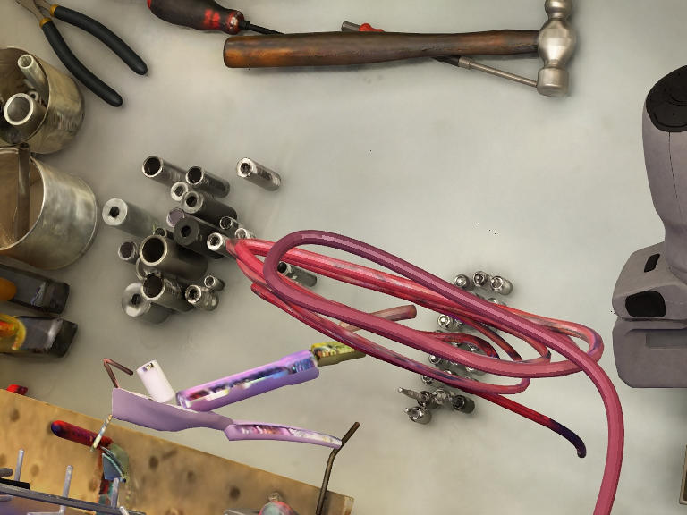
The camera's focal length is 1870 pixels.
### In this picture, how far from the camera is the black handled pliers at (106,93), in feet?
6.1 feet

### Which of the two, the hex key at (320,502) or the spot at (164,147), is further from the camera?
The spot at (164,147)

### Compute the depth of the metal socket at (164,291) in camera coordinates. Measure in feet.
5.7 feet

